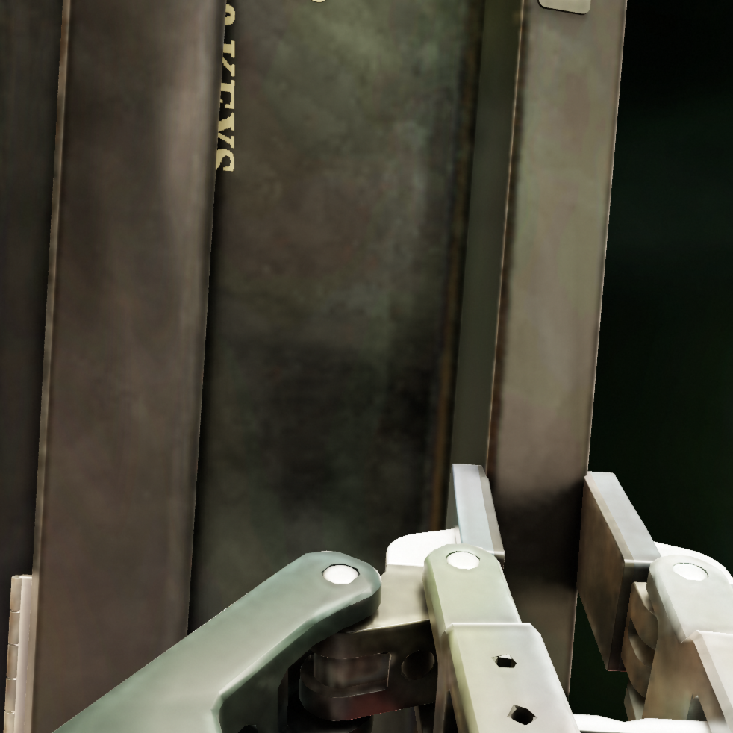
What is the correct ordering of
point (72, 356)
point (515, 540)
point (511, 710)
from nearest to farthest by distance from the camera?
1. point (511, 710)
2. point (515, 540)
3. point (72, 356)

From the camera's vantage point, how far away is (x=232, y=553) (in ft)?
0.68

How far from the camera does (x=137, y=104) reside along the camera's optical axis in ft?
0.64

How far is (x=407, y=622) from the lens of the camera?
11.5cm

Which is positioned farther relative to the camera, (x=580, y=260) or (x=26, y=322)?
(x=26, y=322)

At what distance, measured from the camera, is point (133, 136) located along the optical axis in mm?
196

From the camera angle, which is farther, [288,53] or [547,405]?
[288,53]

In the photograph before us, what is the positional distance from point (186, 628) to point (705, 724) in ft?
0.46

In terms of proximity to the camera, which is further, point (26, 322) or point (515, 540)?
point (26, 322)

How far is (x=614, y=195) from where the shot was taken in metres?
0.26

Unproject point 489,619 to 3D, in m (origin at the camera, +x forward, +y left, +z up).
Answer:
(0.106, -0.016, -0.034)

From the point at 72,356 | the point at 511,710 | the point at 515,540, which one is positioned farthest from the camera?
the point at 72,356

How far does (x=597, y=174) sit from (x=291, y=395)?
0.09 meters

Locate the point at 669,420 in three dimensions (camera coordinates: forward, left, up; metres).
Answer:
(0.252, -0.096, -0.017)

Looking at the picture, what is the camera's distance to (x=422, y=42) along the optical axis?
0.21 meters

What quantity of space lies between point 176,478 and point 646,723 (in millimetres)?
132

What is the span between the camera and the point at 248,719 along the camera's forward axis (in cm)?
9.6

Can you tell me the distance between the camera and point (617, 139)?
0.27 meters

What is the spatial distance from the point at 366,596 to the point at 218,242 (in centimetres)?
11.9

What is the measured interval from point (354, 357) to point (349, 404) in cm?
1.2

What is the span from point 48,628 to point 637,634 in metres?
0.14

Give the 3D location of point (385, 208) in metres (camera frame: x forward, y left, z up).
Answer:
(0.208, -0.005, 0.040)

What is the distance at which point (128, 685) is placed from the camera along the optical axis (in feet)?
0.30
